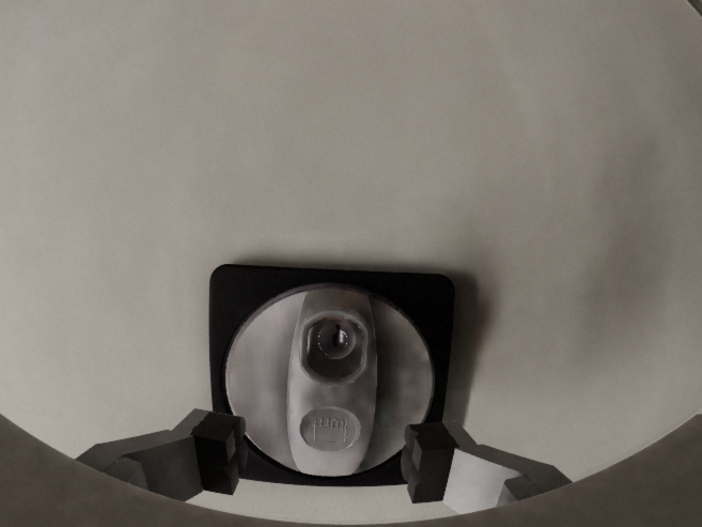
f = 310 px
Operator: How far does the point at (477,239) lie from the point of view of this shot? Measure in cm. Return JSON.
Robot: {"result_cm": 11.0}
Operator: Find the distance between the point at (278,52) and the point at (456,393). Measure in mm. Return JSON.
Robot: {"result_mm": 157}
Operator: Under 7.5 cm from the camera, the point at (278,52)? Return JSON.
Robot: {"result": false}
